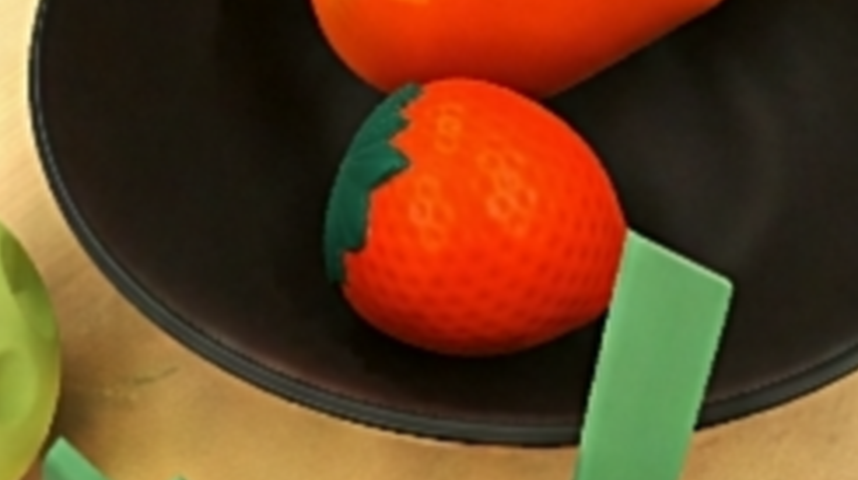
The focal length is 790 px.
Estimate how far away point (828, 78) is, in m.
0.164
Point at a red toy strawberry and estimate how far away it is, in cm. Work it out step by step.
Pixel: (478, 275)
Edge pixels: (444, 353), (510, 91)
Apparent size = sqrt((510 - 444)^2 + (353 - 91)^2) = 270 px
Physical size: about 4.2 cm
Distance = focal length * physical size / apparent size = 790 * 4.2 / 270 = 12.3 cm
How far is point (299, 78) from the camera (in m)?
0.172
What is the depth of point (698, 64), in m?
0.181
